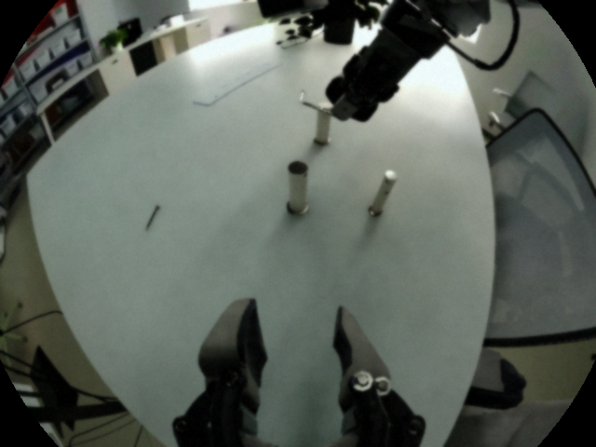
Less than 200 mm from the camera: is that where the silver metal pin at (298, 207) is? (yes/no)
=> No.
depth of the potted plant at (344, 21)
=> I'd estimate 587 mm.
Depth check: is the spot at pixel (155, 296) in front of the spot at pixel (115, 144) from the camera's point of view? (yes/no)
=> Yes.
